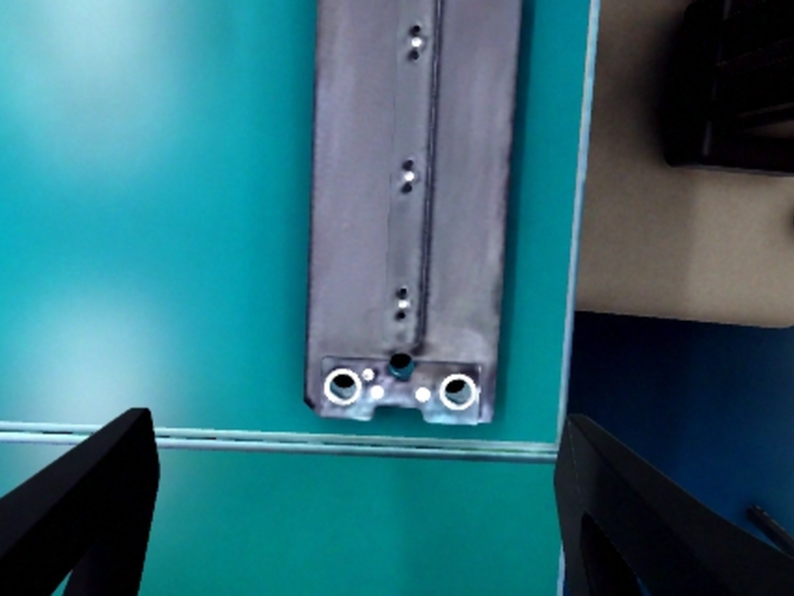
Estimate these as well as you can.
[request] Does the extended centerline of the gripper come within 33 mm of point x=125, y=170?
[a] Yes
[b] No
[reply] b
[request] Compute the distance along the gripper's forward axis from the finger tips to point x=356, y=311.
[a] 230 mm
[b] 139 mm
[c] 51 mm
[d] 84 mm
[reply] d
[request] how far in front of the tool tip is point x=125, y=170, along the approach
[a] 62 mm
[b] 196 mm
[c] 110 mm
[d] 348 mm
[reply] c
